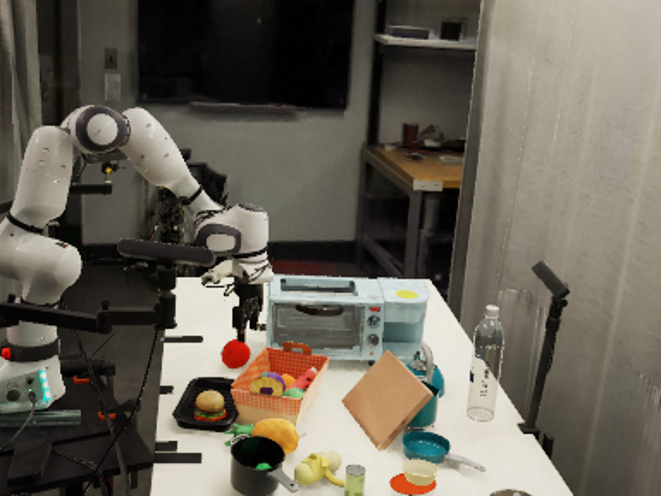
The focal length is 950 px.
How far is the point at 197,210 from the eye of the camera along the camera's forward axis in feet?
7.824

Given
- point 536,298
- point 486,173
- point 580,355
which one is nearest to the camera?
point 580,355

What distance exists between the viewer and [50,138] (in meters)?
2.090

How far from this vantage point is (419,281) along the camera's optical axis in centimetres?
272.2

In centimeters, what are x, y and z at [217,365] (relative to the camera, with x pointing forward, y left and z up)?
(259.5, 31.0, -32.4)

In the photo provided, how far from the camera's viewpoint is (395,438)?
2213mm

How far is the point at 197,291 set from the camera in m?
3.127

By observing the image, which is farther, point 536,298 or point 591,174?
point 536,298

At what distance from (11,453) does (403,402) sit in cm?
89.8

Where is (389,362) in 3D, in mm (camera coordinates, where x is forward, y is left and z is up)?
(2387, -149, -288)

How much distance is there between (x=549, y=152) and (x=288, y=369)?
1.338 m

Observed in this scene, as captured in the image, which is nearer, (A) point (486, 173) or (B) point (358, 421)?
(B) point (358, 421)

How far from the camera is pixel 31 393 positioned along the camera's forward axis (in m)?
2.130

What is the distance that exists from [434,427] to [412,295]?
1.374ft

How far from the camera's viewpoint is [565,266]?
3076mm

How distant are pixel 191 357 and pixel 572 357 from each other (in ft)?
4.009

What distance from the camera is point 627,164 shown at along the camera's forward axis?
2.776 m

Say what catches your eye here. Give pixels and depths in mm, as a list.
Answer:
- clear water bottle [479,395]: 2348 mm
- black pot [264,448]: 2057 mm
- brown panel [381,403]: 2305 mm
- teal pan [441,446]: 2235 mm
